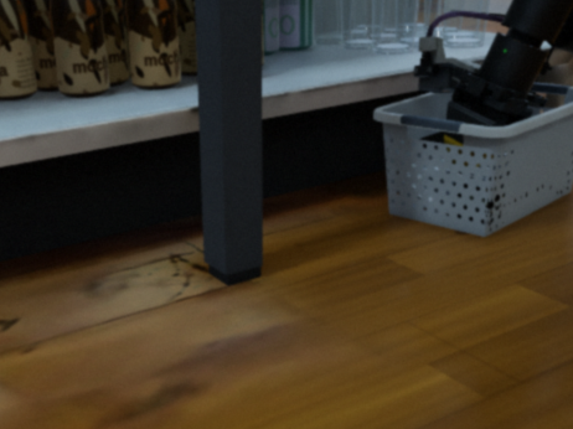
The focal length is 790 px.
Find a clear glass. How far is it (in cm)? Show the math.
Location: (390, 35)
Edges: (372, 13), (416, 13)
Apparent size = 416 - 372 = 44 px
True size: about 5.8 cm
Depth = focal length * true size / apparent size = 790 * 5.8 / 44 = 104.1 cm
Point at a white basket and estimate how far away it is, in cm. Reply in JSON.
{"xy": [542, 164], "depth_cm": 88.1}
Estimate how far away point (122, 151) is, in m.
0.874
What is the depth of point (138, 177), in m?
0.895
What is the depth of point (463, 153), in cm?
82.2
